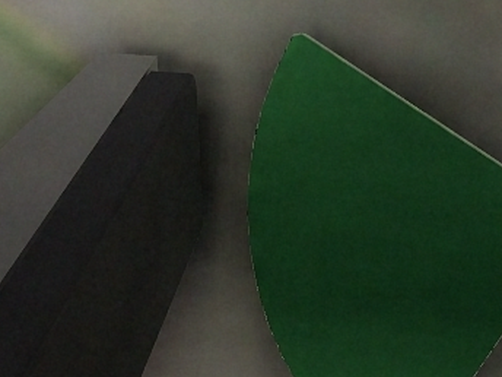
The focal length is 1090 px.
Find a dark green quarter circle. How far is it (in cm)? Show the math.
Position in the image: (381, 200)
Edges: (248, 190), (490, 352)
Span in the image = √((490 − 248)² + (352 − 190)²) = 291 px
Real span ≈ 2.2 cm
Depth = focal length × real span ÷ span in the image = 1090 × 2.2 ÷ 291 = 8.2 cm
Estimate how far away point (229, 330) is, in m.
0.09
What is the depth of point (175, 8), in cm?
8.2
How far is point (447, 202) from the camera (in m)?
0.08
